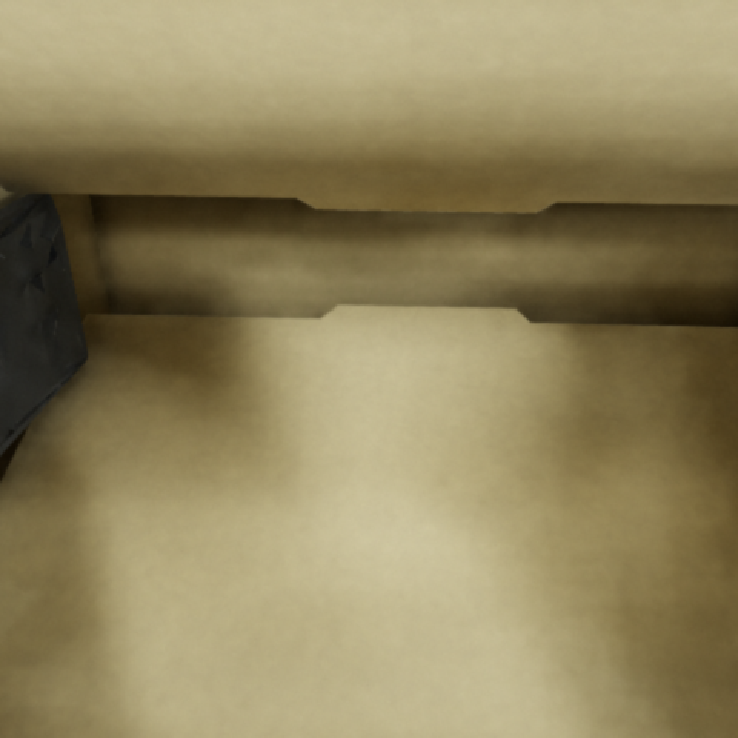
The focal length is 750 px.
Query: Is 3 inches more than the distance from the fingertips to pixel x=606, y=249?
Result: yes
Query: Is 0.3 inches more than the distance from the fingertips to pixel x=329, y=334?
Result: no
